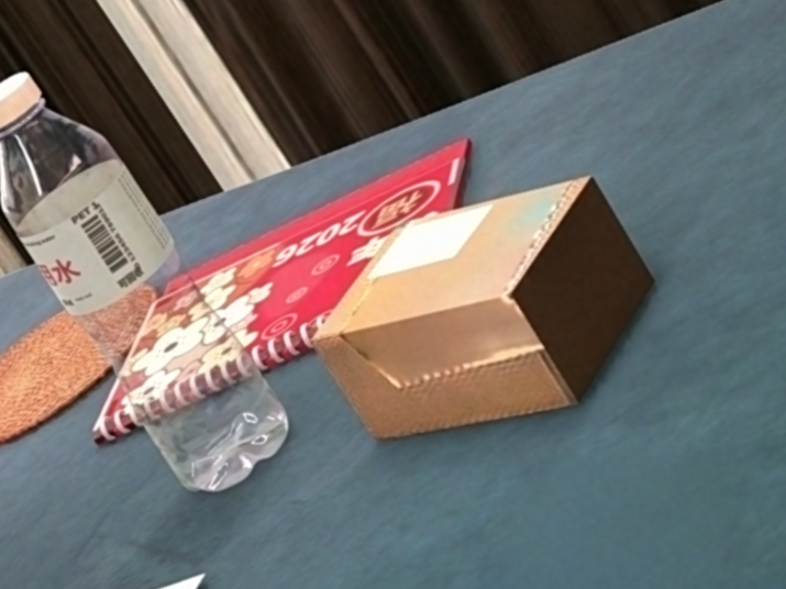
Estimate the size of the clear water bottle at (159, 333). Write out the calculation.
Actual span ≈ 20.0 cm
Endpoints: (17, 118), (250, 472)
Span in the image = √((250 − 17)² + (472 − 118)²) = 424 px
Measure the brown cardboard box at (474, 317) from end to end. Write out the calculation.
Actual span ≈ 15.0 cm
Endpoints: (319, 356), (650, 273)
Span in the image = √((650 − 319)² + (356 − 273)²) = 341 px
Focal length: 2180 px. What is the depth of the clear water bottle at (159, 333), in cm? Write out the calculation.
Distance from the camera = focal length × actual span ÷ span in the image = 2180 × 20.0 ÷ 424 = 102.8 cm
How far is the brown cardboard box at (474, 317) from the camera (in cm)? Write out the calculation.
Distance from the camera = focal length × actual span ÷ span in the image = 2180 × 15.0 ÷ 341 = 95.9 cm
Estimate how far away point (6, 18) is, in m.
1.841
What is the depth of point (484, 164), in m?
1.202
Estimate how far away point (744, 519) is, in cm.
76.8
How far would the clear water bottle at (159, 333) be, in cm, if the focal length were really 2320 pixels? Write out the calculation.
Distance from the camera = focal length × actual span ÷ span in the image = 2320 × 20.0 ÷ 424 = 109.4 cm
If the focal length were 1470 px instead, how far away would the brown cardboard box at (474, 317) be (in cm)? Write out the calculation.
Distance from the camera = focal length × actual span ÷ span in the image = 1470 × 15.0 ÷ 341 = 64.7 cm
